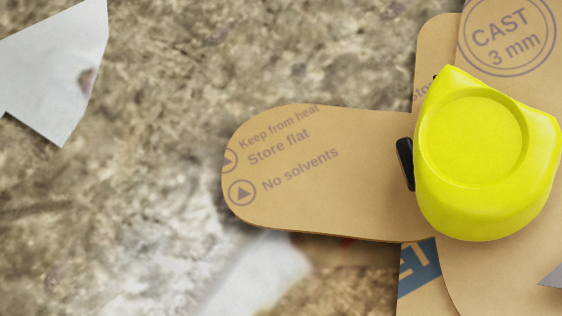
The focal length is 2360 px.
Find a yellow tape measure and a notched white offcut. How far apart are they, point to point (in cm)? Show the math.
Yellow tape measure: pixel (501, 156), depth ≈ 118.6 cm
Notched white offcut: pixel (47, 54), depth ≈ 126.8 cm
Difference in the image plane ≈ 24.3 cm
Depth difference = 126.8 - 118.6 = 8.2 cm
Total distance = √(difference in the image plane² + depth difference²) = √(24.3² + 8.2²) = 25.6 cm
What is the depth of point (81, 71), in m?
1.263
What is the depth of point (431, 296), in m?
1.205
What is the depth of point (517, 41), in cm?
124.8
